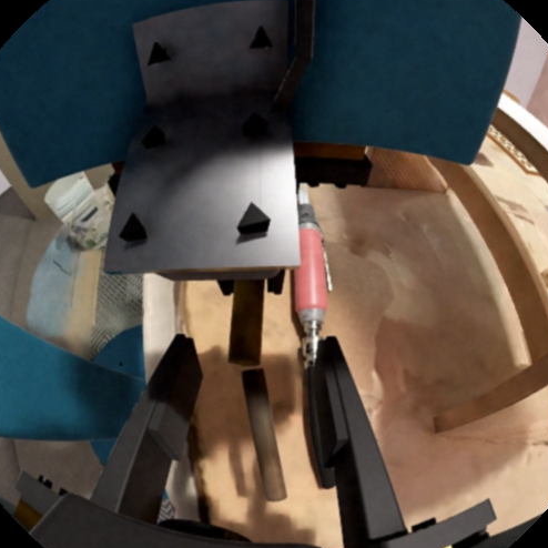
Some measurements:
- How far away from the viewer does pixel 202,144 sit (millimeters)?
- 33mm
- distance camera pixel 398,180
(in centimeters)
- 29.2cm
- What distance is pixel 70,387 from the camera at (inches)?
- 9.7in
